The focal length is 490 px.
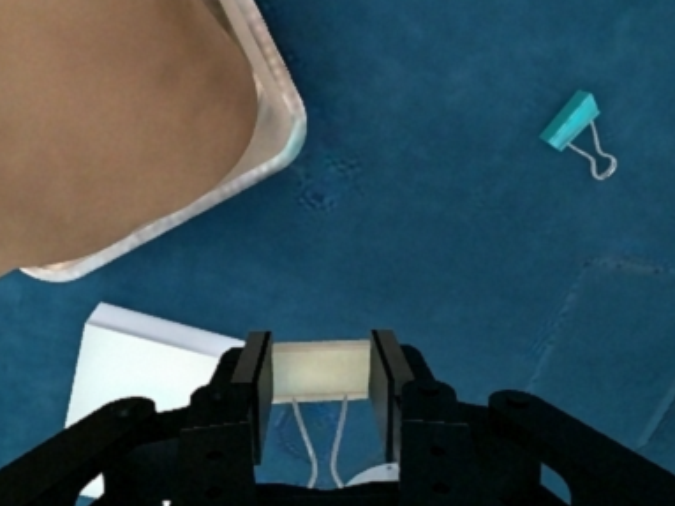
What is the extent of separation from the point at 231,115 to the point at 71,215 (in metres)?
0.074

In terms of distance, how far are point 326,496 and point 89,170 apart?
146 millimetres

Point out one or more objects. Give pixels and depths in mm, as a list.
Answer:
- teal binder clip (577,111): 265 mm
- cream binder clip (312,372): 155 mm

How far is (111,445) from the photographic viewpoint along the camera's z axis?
3.59 inches

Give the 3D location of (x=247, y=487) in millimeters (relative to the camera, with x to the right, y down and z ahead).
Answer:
(-13, 34, 72)

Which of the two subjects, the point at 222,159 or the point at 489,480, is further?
the point at 222,159

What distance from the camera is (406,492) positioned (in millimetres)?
71

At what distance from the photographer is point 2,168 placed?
6.46 inches

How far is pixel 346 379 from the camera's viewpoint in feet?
0.513

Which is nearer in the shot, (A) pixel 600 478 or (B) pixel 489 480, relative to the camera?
(A) pixel 600 478

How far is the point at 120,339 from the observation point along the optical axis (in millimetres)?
302

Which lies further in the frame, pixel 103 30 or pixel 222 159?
pixel 222 159

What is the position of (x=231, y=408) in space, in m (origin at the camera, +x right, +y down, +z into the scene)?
(-0.022, 0.033, 0.103)

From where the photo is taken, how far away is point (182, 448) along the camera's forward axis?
0.081 m

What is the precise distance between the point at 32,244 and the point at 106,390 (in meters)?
0.165

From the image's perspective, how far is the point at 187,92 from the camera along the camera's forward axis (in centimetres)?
17.9

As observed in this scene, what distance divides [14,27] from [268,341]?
0.421 ft

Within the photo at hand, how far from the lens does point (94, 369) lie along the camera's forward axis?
1.022 ft
